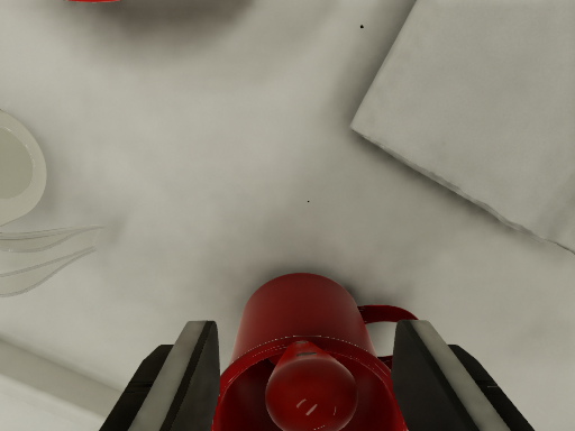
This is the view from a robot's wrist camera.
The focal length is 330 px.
Query: What is the distance between the camera and the red spoon at [313, 386]?
Result: Approx. 56 mm
Query: Looking at this photo, what's the depth of the point at [184, 188]?
Result: Approx. 199 mm
Query: Using depth, how far is the red spoon at [313, 386] from the point at [184, 188]?
Result: Approx. 164 mm
Query: Estimate how far from the lens the point at [446, 45] is.
Result: Approx. 158 mm
Query: Can you tell how far the point at [325, 17] is from the camera?
Result: Approx. 175 mm
Query: How far is it from the point at [446, 45] over to the point at [249, 0]?
Result: Approx. 102 mm
Query: How far from the camera would you say the point at [253, 373] is?
Result: Approx. 211 mm
